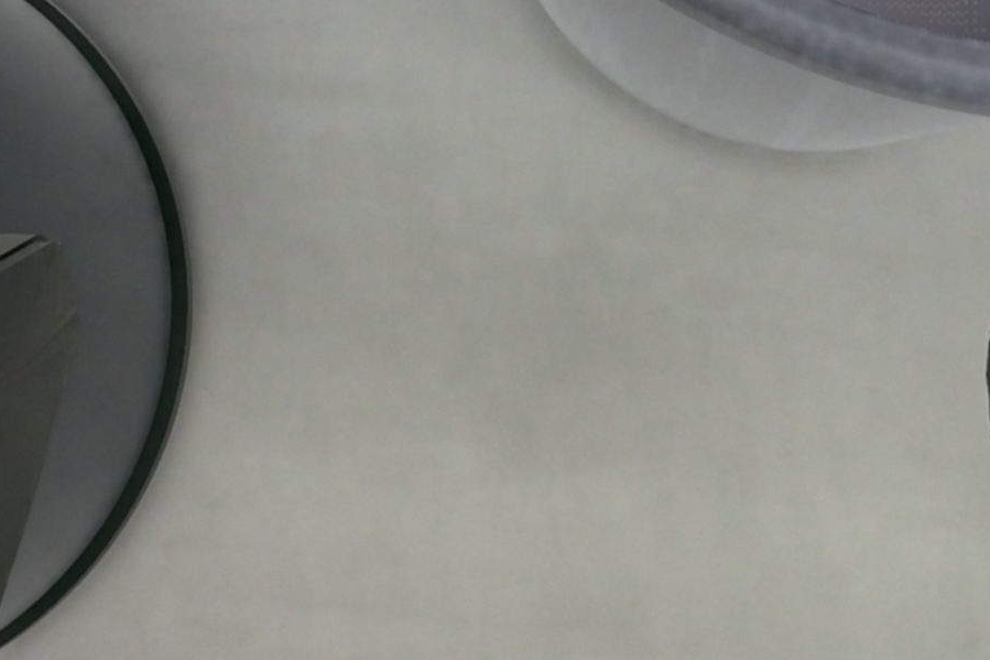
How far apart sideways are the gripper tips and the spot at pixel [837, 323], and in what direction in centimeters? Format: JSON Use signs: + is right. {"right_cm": 8.2}
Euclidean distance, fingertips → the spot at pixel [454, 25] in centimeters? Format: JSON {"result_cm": 35.9}
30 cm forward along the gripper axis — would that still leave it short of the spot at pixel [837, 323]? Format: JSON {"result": false}
